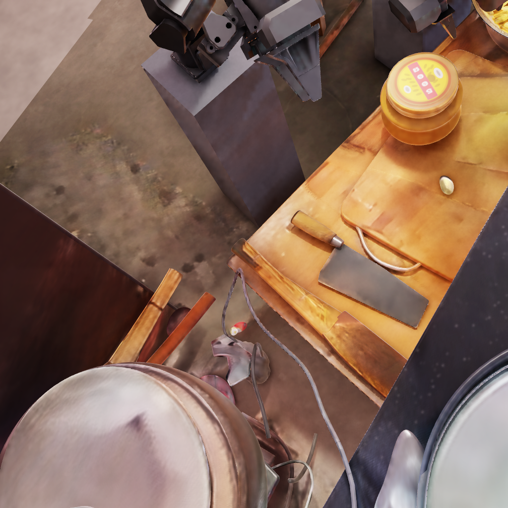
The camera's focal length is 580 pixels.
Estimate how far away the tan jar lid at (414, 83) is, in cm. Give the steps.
Real size ≈ 10.6 cm
Edges: (386, 83), (458, 83)
Size in the image = 458 - 386 = 72 px
Depth = focal length × real size / size in the image = 580 × 10.6 / 72 = 85.4 cm
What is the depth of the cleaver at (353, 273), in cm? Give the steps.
Real size ≈ 7.1 cm
Edges: (340, 292), (365, 257)
Size in the image = √((365 - 340)² + (292 - 257)²) = 43 px
Depth = focal length × real size / size in the image = 580 × 7.1 / 43 = 95.8 cm
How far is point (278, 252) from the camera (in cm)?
99.8
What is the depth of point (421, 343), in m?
0.666
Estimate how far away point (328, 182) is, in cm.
102.0
